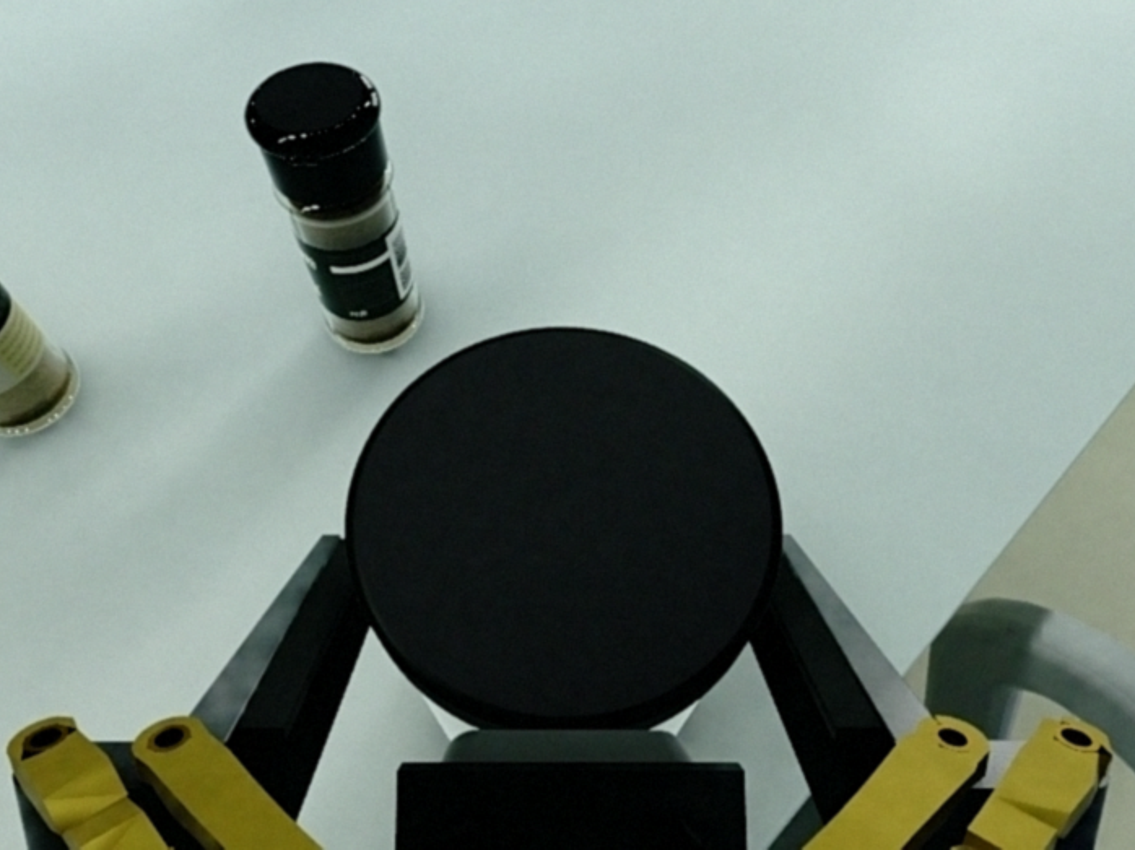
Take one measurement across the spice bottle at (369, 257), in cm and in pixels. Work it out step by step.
Real size ≈ 3.6 cm
Endpoints: (308, 271), (408, 249)
Apparent size = sqrt((408 - 308)^2 + (271 - 249)^2) = 102 px
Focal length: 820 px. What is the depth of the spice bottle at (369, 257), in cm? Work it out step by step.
Depth = focal length * real size / apparent size = 820 * 3.6 / 102 = 28.9 cm
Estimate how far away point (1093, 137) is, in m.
0.393
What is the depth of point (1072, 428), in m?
0.306
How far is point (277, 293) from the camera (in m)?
0.344
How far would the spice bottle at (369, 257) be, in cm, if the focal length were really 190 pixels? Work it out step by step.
Depth = focal length * real size / apparent size = 190 * 3.6 / 102 = 6.7 cm
